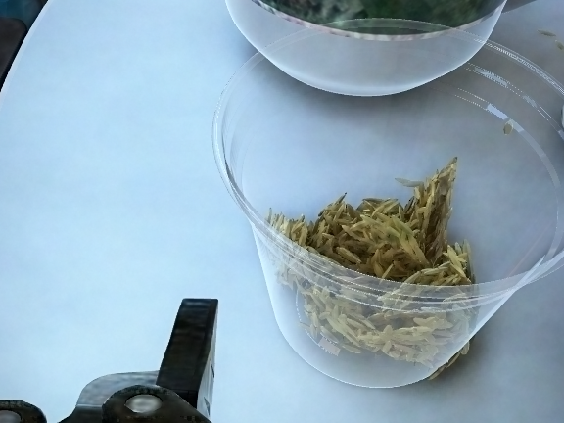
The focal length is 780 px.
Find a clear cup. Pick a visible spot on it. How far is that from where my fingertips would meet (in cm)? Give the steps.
Where the fingertips would meet: at (417, 324), depth: about 17.0 cm
Clear cup: at (483, 93), depth: about 22.4 cm
Forward = object depth - fingertip depth = 22.4 - 17.0 = 5.4 cm
Right of the fingertips: about 2.8 cm
Down from the fingertips: about -5.8 cm
Total distance = sqrt(forward^2 + right^2 + down^2) = sqrt(5.4^2 + 2.8^2 + (-5.8)^2) = 8.4 cm
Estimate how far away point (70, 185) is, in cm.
27.1
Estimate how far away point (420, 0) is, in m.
0.26
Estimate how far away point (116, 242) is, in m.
0.26
